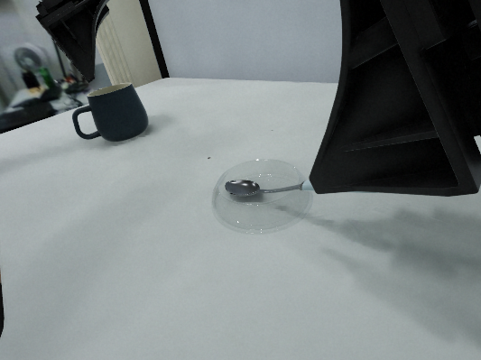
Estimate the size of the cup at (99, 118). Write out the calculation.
True size ≈ 12.2 cm
Edges: (75, 127), (142, 104)
Size in pixels = sqrt((142 - 75)^2 + (127 - 104)^2) = 71 px
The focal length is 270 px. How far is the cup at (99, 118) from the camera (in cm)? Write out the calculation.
Distance from the camera = focal length * true size / size in pixels = 270 * 12.2 / 71 = 46.4 cm
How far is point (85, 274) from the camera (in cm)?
21.9
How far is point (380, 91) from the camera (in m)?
0.112
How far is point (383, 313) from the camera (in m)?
0.147
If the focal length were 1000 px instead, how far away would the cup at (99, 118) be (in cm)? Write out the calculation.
Distance from the camera = focal length * true size / size in pixels = 1000 * 12.2 / 71 = 171.8 cm
